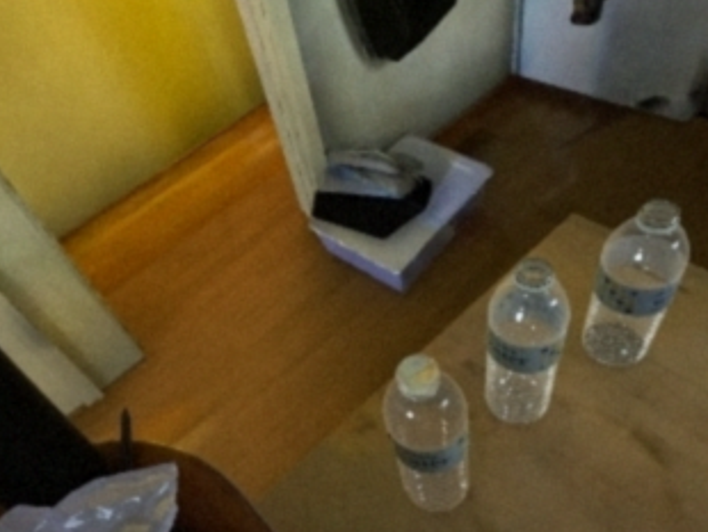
Q: What's the actual width of the white container @ column 435, row 188 (mm)?
A: 511 mm
Q: Which one is closer up, the white container @ column 435, row 188 or the clear water bottle @ column 521, row 361?
A: The clear water bottle
Q: Distance of the white container @ column 435, row 188 relative to the clear water bottle @ column 521, row 361 (mm)?
A: 1528 mm
